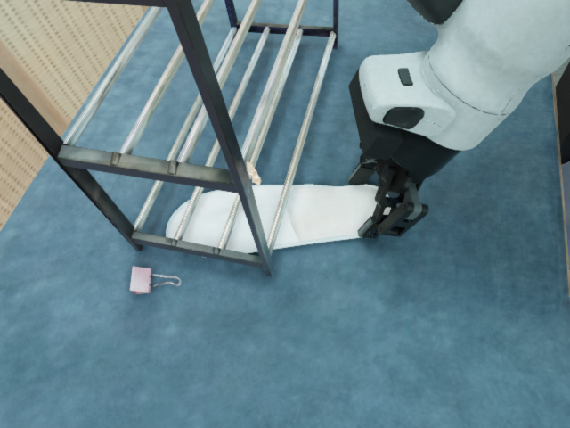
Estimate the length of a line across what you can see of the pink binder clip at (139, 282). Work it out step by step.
Physical size ≈ 3.3 cm
Edge pixels: (139, 294), (141, 267)
Apparent size = √((141 − 139)² + (294 − 267)²) = 27 px
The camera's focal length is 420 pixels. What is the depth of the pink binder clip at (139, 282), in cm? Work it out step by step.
Distance = focal length × physical size ÷ apparent size = 420 × 3.3 ÷ 27 = 51.3 cm
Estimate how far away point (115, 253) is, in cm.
54.6
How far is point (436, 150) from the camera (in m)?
0.384
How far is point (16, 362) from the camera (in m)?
0.486
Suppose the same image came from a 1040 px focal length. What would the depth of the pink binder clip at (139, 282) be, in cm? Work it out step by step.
Distance = focal length × physical size ÷ apparent size = 1040 × 3.3 ÷ 27 = 127.1 cm
